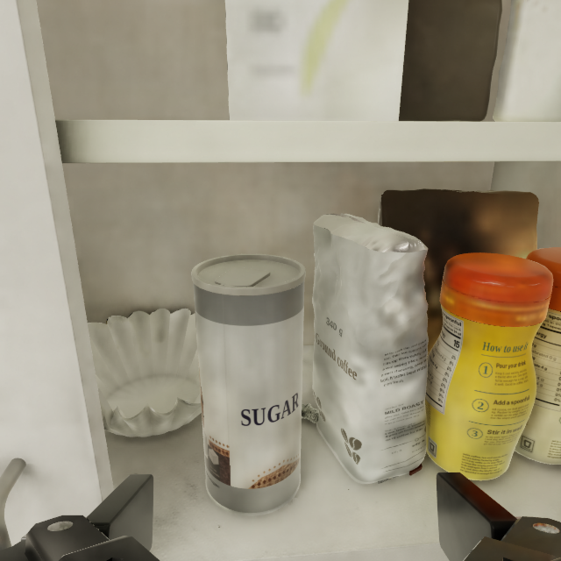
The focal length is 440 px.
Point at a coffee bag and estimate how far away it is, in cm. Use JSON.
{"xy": [384, 440], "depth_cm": 34.7}
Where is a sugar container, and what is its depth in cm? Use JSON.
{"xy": [261, 332], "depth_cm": 27.7}
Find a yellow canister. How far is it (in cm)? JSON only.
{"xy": [472, 387], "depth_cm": 32.4}
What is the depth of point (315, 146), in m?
0.211
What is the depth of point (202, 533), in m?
0.311
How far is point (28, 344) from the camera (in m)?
0.204
